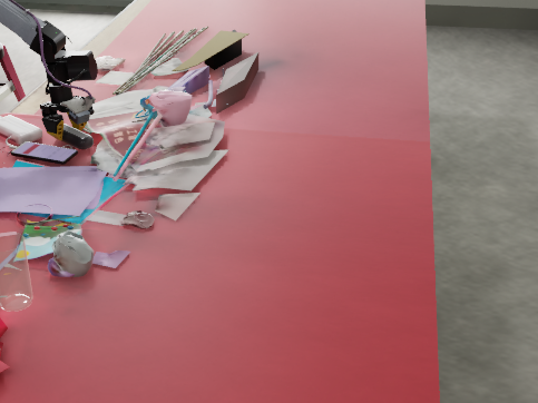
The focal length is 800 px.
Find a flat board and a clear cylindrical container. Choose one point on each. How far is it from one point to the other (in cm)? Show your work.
Flat board: at (228, 40), depth ≈ 264.3 cm
Clear cylindrical container: at (13, 293), depth ≈ 144.6 cm
Offset across the image ≈ 78.0 cm
Depth offset = 264.3 - 144.6 = 119.7 cm
Distance = sqrt(offset across the image^2 + depth offset^2) = sqrt(78.0^2 + 119.7^2) = 142.9 cm
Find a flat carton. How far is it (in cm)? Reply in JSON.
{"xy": [237, 87], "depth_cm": 231.8}
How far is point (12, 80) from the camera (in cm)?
372.6
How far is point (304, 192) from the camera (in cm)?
185.8
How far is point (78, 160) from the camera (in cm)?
201.4
